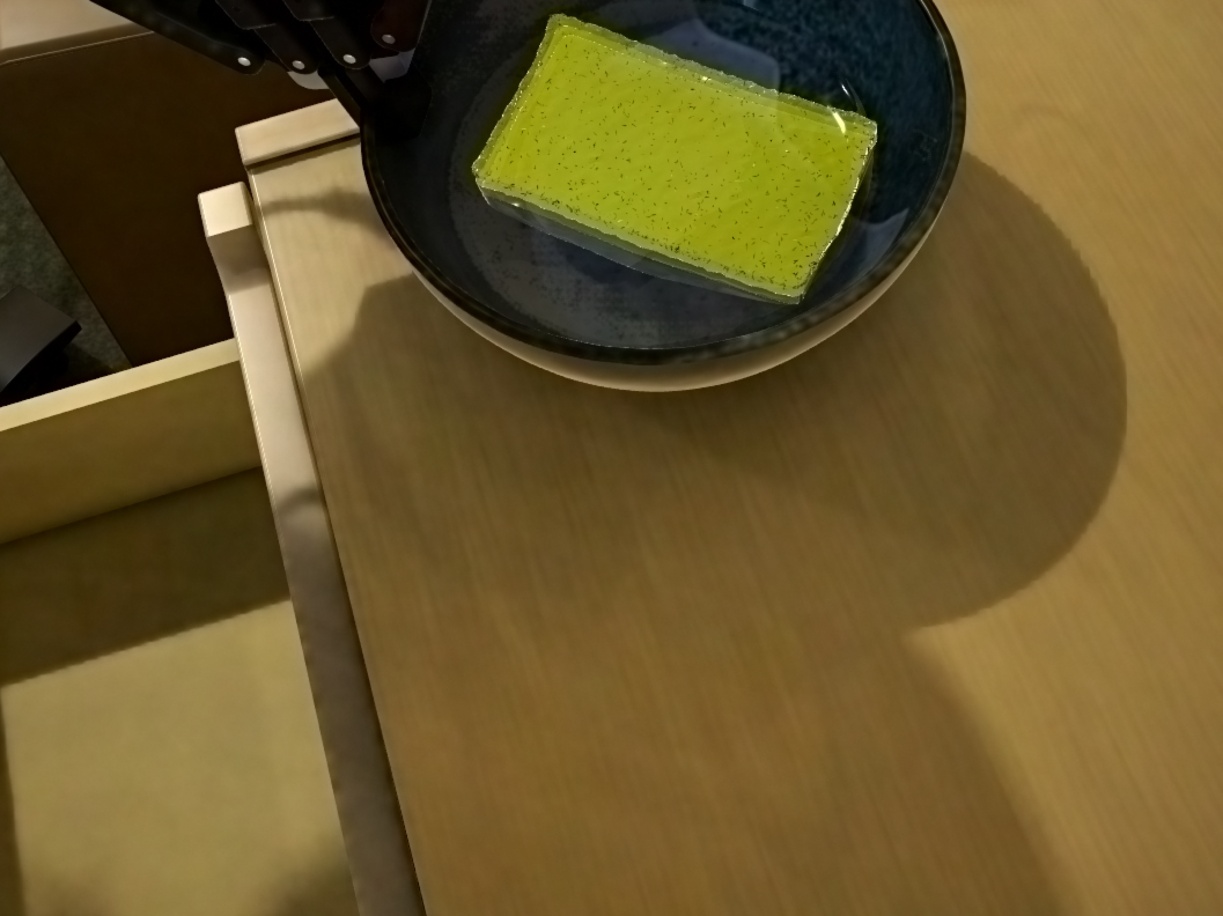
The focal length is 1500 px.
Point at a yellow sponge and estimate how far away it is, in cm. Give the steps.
Pixel: (574, 174)
Opposite edges: (505, 109), (843, 224)
Size in pixels = √((843 − 505)² + (224 − 109)²) = 357 px
Actual size ≈ 11.8 cm
Depth = focal length × actual size ÷ size in pixels = 1500 × 11.8 ÷ 357 = 49.6 cm
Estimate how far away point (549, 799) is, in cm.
43.8
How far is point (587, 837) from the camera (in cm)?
43.2
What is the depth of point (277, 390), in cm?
55.6
